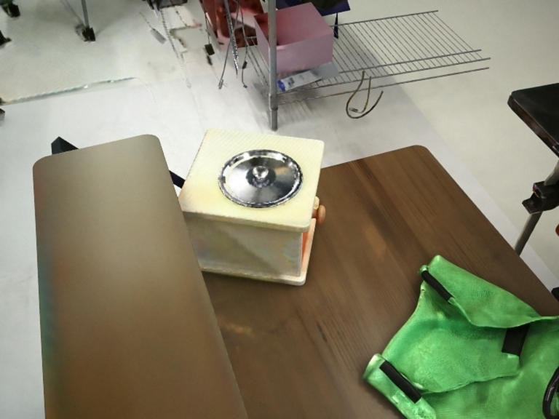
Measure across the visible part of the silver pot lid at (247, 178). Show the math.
Actual size ≈ 9.9 cm
Edge pixels: (217, 178), (303, 178)
Size in pixels = 303 − 217 = 86 px
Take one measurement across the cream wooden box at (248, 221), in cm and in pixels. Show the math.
Actual size ≈ 18.0 cm
Edge pixels: (242, 277), (260, 134)
Size in pixels = √((260 − 242)² + (277 − 134)²) = 144 px
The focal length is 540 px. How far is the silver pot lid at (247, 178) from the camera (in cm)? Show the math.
Distance = focal length × actual size / size in pixels = 540 × 9.9 / 86 = 62.2 cm
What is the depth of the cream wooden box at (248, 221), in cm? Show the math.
Distance = focal length × actual size / size in pixels = 540 × 18.0 / 144 = 67.5 cm
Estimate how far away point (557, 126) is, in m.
0.764
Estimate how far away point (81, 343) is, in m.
0.459
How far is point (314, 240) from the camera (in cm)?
70.4
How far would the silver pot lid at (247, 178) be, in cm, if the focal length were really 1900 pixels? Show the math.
Distance = focal length × actual size / size in pixels = 1900 × 9.9 / 86 = 218.7 cm
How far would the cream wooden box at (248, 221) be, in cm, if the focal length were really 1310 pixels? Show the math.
Distance = focal length × actual size / size in pixels = 1310 × 18.0 / 144 = 163.8 cm
